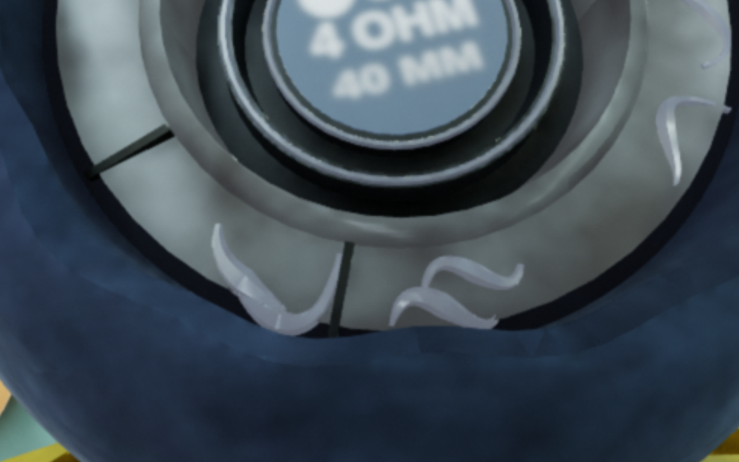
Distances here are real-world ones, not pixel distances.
point-to-point distance the spot at [268, 438]–the spot at [738, 165]: 0.04m
the spot at [318, 423] camera distance: 0.02m
the spot at [738, 165] distance to camera: 0.03m
the spot at [437, 95] depth estimate: 0.04m
measured depth of the spot at [633, 43]: 0.04m
